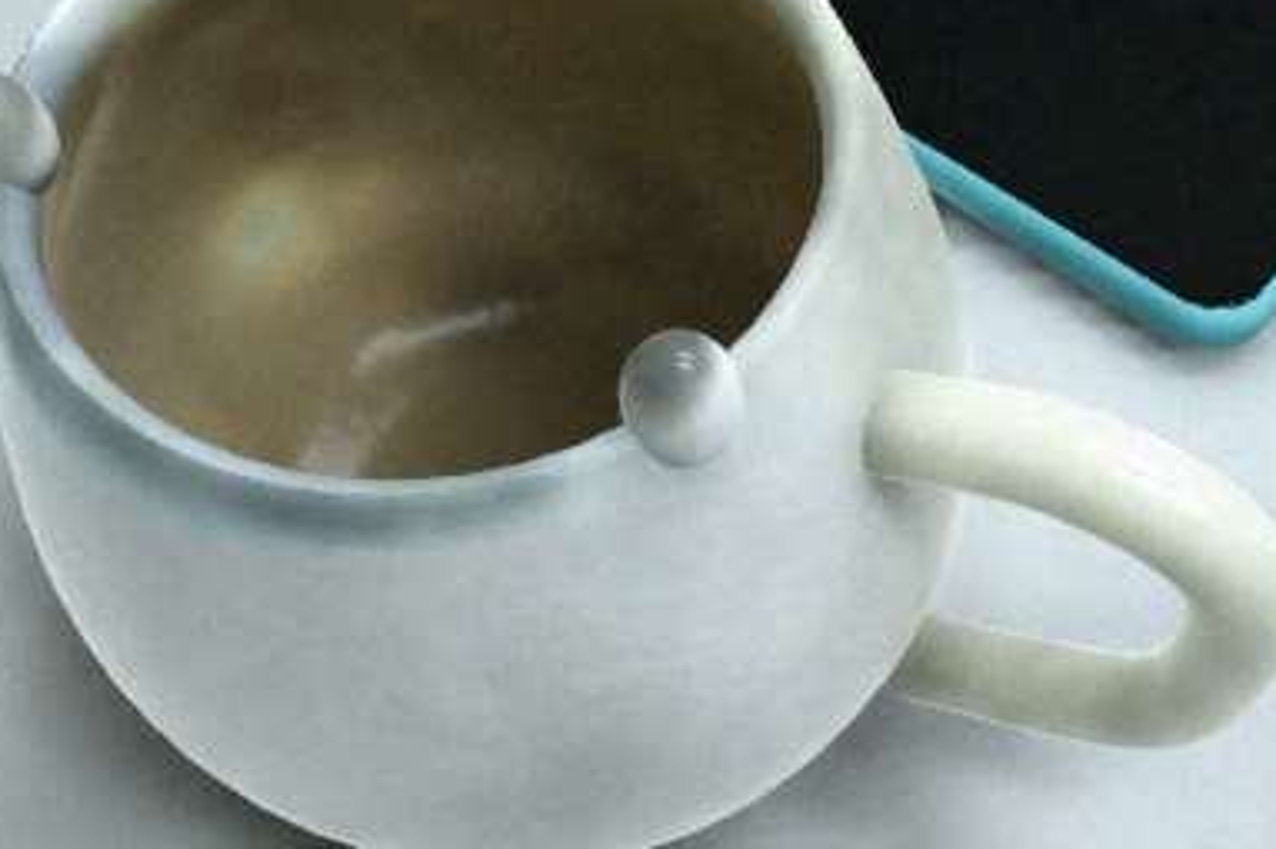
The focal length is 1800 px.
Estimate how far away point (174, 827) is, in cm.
24.3
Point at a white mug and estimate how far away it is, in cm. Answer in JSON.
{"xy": [421, 554], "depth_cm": 15.9}
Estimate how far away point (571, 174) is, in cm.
27.2
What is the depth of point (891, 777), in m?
0.243
